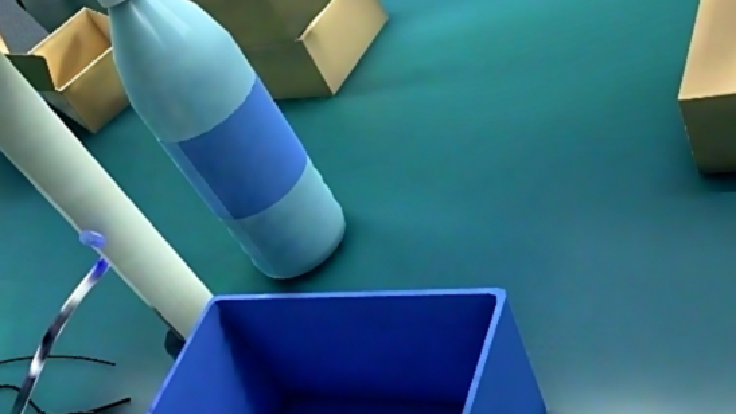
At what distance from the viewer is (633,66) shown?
57.3 centimetres

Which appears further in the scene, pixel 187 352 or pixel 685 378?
pixel 187 352

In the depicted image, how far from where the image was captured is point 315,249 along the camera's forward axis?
1.817ft

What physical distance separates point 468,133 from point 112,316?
0.936ft

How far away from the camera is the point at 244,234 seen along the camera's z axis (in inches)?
21.43

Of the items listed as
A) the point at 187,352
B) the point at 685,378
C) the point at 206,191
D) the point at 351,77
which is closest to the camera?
the point at 685,378

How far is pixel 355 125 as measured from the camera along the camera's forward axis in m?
0.669

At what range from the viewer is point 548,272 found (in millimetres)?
477

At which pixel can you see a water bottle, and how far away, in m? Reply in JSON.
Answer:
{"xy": [280, 231], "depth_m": 0.538}

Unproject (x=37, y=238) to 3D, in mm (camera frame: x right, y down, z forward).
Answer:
(-295, 28, 774)

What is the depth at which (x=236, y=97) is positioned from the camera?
491mm

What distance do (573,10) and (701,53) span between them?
0.193 metres

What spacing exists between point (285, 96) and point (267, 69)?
0.029 meters

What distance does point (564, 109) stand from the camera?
1.877 feet

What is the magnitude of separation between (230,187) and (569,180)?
0.197 meters

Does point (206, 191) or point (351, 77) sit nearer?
point (206, 191)

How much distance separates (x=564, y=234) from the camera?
0.492 meters

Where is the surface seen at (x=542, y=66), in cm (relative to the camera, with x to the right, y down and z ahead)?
(11.8, -9.5, 61.6)
